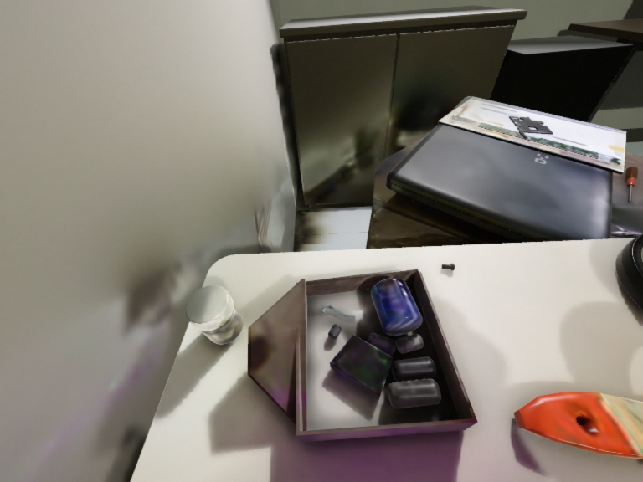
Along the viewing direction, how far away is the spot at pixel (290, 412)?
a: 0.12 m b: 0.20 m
a
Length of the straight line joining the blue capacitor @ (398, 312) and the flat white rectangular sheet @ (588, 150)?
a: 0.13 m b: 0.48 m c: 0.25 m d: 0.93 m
b
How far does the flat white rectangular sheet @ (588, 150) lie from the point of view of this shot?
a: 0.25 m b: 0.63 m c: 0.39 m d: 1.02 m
c
